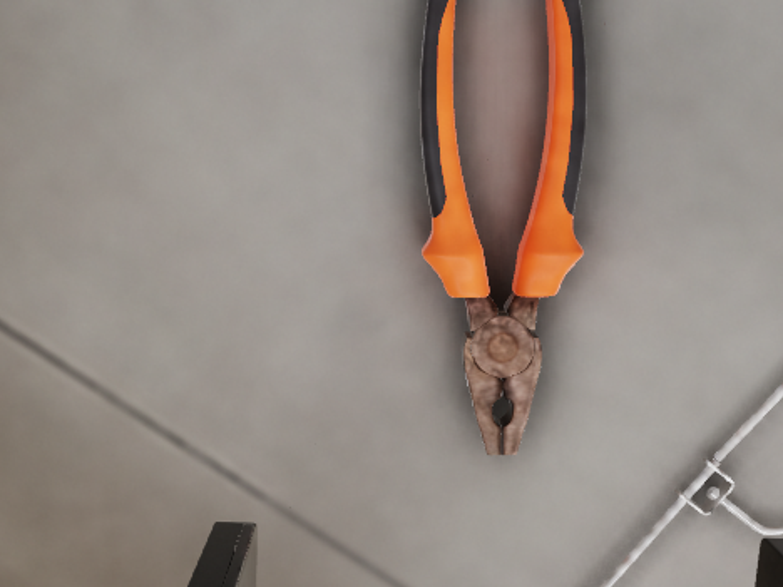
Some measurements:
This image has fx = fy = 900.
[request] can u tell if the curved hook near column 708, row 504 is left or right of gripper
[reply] right
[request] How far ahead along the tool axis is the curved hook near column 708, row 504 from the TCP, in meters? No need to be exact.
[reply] 0.13 m
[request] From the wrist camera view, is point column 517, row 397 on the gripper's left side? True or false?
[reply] false
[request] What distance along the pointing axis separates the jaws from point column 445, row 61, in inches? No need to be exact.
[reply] 5 in
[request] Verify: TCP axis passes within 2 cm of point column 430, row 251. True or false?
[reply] false
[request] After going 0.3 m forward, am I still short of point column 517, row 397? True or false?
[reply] false
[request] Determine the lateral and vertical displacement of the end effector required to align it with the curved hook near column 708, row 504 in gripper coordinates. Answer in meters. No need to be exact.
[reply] 0.09 m right / 0.05 m down
